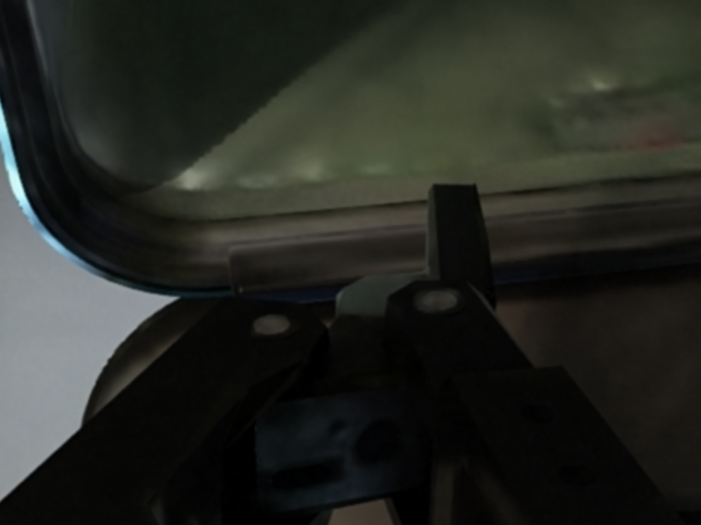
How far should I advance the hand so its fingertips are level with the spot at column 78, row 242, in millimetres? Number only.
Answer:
39
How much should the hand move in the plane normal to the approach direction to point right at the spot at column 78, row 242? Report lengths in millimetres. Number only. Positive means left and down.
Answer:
89, 16
